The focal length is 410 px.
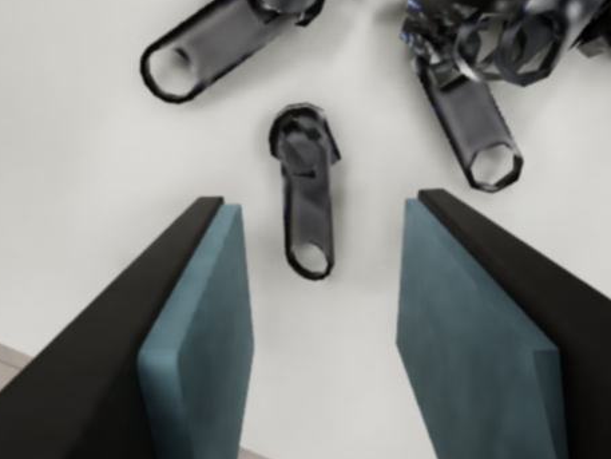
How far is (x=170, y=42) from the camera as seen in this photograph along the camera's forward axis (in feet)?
0.218

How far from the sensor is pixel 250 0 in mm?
64

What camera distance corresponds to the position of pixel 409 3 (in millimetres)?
63

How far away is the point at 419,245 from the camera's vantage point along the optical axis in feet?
0.191

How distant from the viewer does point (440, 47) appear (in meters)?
0.061

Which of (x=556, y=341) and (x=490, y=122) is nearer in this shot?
(x=556, y=341)

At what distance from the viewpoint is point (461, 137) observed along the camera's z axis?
7.4 centimetres

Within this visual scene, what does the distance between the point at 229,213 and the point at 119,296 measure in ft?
0.084

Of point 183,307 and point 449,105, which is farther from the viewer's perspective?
point 449,105

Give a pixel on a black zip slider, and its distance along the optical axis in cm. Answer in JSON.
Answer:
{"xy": [197, 36], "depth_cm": 6.6}

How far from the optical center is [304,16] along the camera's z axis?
0.214 ft

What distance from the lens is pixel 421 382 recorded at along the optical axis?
0.059 metres

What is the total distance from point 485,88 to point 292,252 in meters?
0.047

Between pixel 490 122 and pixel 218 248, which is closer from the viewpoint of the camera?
pixel 218 248

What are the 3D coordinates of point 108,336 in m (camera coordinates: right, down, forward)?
(-0.015, 0.008, 0.031)

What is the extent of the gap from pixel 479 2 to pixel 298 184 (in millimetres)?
41

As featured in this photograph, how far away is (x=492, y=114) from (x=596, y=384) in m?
0.056

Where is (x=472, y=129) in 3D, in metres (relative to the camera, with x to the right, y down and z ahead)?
(0.030, -0.018, 0.073)
